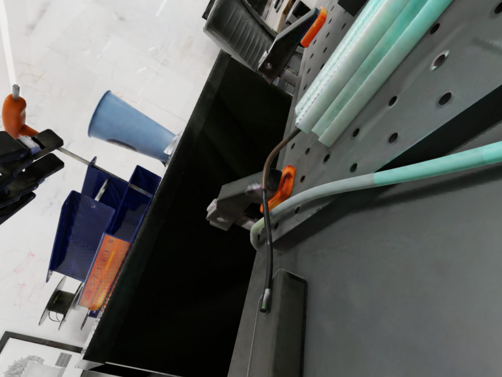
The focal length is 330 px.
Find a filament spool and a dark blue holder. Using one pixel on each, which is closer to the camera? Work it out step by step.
Filament spool: at (60, 296), depth: about 124.8 cm
Dark blue holder: at (87, 234), depth: about 41.8 cm
Depths: 41.8 < 124.8
Answer: dark blue holder
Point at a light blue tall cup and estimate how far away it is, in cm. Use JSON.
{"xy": [143, 137], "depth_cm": 58.3}
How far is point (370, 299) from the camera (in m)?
0.13
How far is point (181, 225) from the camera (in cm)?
40.2
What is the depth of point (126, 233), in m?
0.54
